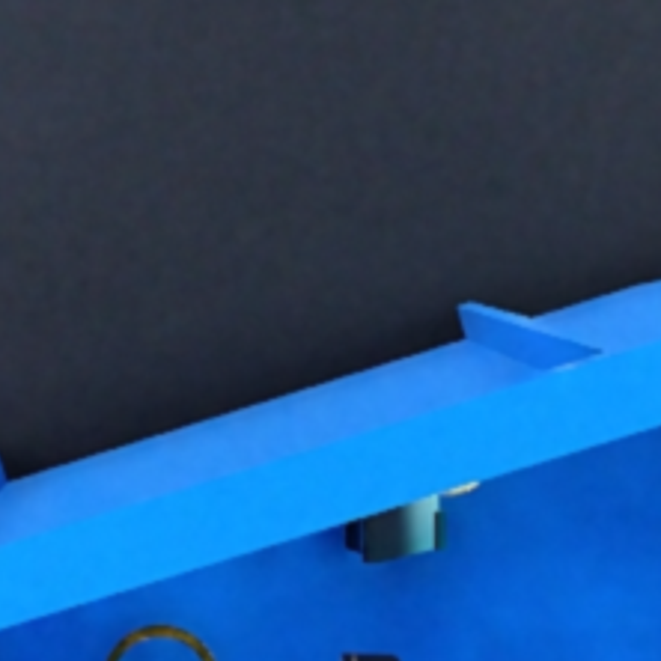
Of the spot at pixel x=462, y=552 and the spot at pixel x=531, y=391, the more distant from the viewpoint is the spot at pixel x=462, y=552.
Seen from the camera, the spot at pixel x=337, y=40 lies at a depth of 18.2 centimetres.
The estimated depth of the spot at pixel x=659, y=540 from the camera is 19.1 centimetres.
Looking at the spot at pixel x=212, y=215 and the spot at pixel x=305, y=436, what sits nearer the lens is the spot at pixel x=305, y=436.
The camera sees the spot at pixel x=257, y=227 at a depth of 18.3 centimetres.
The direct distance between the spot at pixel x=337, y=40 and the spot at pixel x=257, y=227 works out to 3.5 centimetres.
